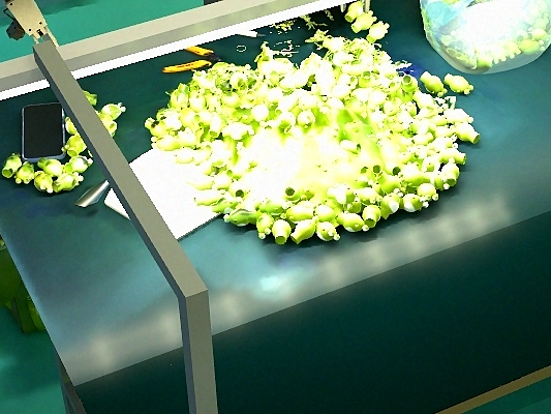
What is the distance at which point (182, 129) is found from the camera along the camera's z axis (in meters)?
2.49

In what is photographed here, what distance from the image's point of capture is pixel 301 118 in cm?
237.2

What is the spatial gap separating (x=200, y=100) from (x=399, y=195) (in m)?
0.43

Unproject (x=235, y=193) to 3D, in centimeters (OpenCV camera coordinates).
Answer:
(-7.2, -2.5, 231.3)

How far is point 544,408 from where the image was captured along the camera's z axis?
2.92 metres

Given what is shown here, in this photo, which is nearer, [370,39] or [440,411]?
[440,411]

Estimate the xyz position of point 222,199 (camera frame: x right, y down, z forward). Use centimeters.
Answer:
(-9.4, -1.4, 231.0)

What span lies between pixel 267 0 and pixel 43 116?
0.61 metres

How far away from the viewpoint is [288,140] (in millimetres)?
2364

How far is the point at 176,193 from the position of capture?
235.8cm

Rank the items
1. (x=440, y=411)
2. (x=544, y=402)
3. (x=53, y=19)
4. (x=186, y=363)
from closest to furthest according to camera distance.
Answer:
1. (x=186, y=363)
2. (x=440, y=411)
3. (x=544, y=402)
4. (x=53, y=19)

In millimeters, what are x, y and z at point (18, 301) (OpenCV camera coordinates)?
(-601, 221, 3045)

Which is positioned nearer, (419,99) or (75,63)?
(75,63)

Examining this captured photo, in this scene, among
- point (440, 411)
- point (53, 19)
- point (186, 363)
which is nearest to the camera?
point (186, 363)

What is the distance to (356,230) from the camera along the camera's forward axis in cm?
227.1

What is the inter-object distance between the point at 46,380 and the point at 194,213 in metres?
0.89

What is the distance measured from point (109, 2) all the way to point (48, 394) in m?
1.62

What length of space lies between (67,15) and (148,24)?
211.5 cm

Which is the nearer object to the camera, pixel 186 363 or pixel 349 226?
pixel 186 363

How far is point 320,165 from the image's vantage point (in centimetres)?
232.5

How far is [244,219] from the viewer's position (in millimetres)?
2283

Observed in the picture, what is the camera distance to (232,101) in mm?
2468

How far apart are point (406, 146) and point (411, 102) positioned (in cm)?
15.7
